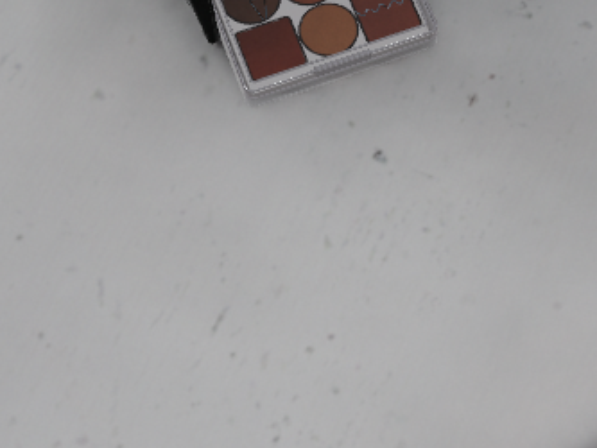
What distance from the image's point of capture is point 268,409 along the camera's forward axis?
17.76 inches

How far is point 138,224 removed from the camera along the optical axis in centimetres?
47.6

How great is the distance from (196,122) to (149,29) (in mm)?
37

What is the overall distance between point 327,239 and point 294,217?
0.01 meters

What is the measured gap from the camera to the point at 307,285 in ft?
1.53

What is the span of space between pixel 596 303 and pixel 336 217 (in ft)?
0.26

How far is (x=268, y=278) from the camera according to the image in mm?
467

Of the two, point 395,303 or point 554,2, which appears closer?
point 395,303

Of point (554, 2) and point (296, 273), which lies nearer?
point (296, 273)

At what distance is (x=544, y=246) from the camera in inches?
18.41

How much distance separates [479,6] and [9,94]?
14.8 centimetres

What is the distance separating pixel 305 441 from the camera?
1.465ft

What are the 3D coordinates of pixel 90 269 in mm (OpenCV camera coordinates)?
(-61, 13, 471)

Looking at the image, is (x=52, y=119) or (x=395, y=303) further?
(x=52, y=119)

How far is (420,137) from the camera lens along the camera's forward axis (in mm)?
484

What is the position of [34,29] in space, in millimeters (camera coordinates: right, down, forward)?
(-82, -61, 506)

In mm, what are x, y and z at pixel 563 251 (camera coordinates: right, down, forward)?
(78, 8, 467)

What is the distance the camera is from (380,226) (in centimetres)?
47.3

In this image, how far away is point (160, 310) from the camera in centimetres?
46.5

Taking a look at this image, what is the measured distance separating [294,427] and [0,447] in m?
0.08

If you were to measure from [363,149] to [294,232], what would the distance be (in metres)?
0.03
